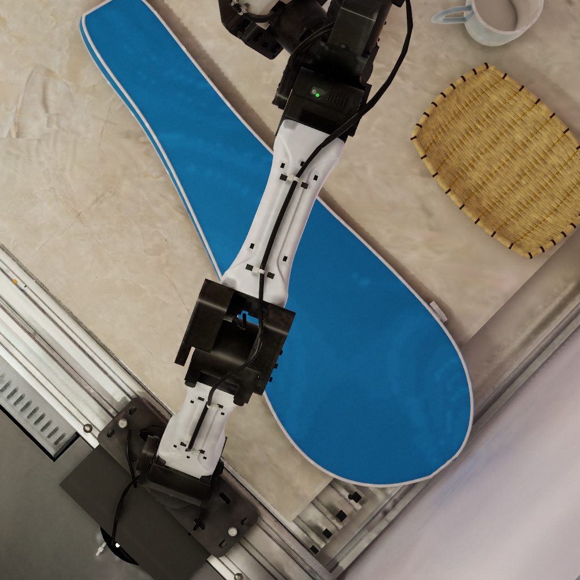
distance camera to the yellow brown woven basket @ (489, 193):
2.07 m.
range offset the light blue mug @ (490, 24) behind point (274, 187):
0.43 m.
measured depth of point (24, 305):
2.04 m.
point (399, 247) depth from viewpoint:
2.07 m.
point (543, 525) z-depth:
1.42 m.
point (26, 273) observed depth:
2.04 m.
